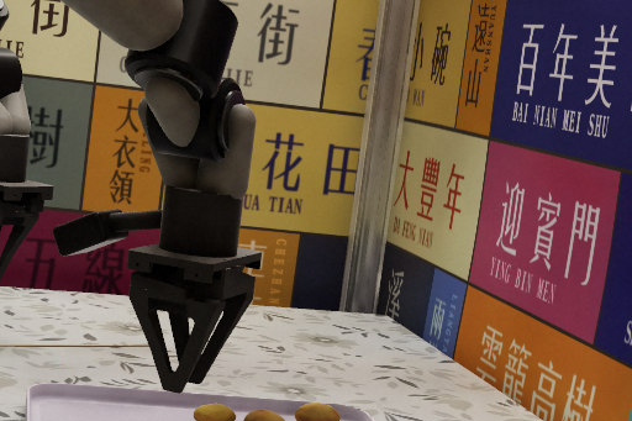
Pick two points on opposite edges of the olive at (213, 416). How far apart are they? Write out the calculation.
Actual size ≈ 3.5 cm
Endpoints: (194, 416), (235, 416)
Size in the image = 235 - 194 = 41 px
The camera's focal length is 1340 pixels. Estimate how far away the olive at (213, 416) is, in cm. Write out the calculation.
Depth = focal length × actual size / size in the image = 1340 × 3.5 / 41 = 114.4 cm
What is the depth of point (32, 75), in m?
1.706
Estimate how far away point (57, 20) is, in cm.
170.0
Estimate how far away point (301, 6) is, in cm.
176.1
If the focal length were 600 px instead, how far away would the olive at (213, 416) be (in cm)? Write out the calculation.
Depth = focal length × actual size / size in the image = 600 × 3.5 / 41 = 51.2 cm
